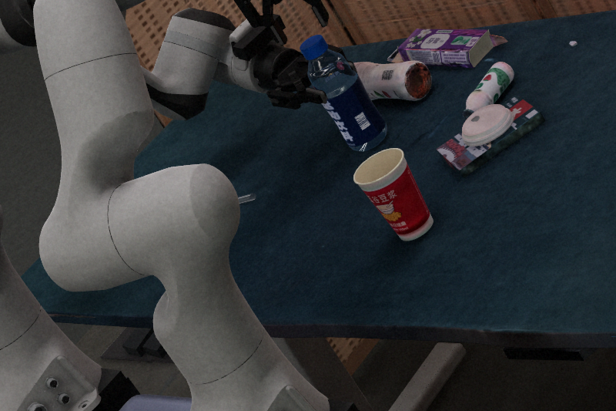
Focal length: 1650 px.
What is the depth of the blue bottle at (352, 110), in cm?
269.3
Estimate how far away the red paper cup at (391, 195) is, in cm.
232.4
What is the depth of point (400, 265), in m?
2.264
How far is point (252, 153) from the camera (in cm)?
283.1
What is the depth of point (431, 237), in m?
2.285
